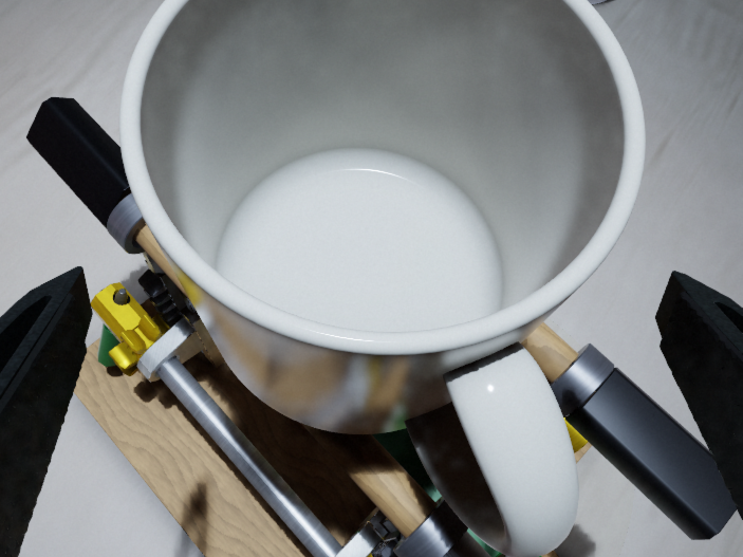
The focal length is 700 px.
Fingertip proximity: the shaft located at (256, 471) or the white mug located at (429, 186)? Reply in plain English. The white mug is closer.
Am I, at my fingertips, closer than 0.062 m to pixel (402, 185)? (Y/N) N
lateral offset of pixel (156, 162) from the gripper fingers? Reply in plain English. 0.037 m to the left or so.
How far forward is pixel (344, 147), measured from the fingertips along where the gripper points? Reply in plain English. Still 0.093 m.
